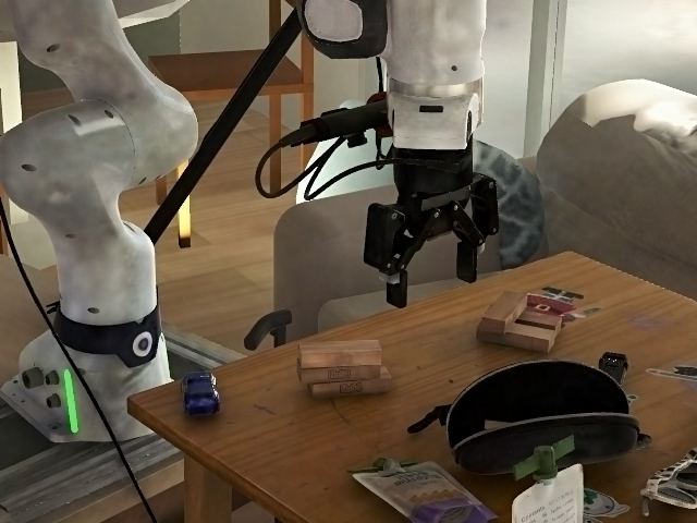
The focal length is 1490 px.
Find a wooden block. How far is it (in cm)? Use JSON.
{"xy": [343, 350], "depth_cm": 137.9}
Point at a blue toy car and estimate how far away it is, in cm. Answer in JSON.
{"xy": [203, 390], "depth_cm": 134.6}
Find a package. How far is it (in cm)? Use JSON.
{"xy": [437, 489], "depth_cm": 119.3}
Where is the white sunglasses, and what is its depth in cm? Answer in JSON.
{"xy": [673, 475], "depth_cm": 125.9}
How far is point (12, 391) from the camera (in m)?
1.805
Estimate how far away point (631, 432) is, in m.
1.247
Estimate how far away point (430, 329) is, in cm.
153.1
